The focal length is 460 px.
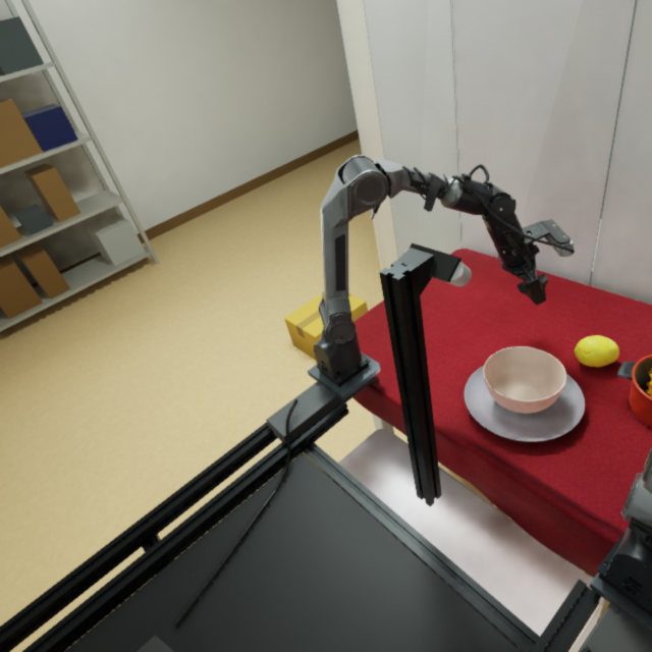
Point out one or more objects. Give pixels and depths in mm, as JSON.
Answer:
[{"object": "yellow lemon", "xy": [594, 346], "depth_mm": 918}, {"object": "pink bowl", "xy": [517, 388], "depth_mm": 933}]

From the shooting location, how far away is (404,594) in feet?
2.266

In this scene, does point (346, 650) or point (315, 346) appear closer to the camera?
point (346, 650)

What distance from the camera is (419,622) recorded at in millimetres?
657

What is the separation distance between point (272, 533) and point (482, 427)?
44.6 cm

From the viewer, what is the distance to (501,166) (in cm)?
120.4

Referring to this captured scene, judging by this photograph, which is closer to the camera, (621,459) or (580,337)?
(621,459)

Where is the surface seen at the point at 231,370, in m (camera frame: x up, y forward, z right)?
(-0.233, 2.397, -0.495)

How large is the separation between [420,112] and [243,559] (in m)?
1.270

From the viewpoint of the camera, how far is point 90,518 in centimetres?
185.2

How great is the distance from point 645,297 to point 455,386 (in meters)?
0.534

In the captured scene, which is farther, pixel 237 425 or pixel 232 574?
pixel 237 425

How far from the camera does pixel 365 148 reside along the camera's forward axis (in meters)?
1.959

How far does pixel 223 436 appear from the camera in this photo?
6.706 feet

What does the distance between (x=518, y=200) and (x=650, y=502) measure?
0.911 metres

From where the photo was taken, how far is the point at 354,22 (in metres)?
1.557

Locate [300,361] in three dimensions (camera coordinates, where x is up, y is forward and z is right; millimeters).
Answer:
(-180, 2337, -133)

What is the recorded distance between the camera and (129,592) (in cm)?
78.2
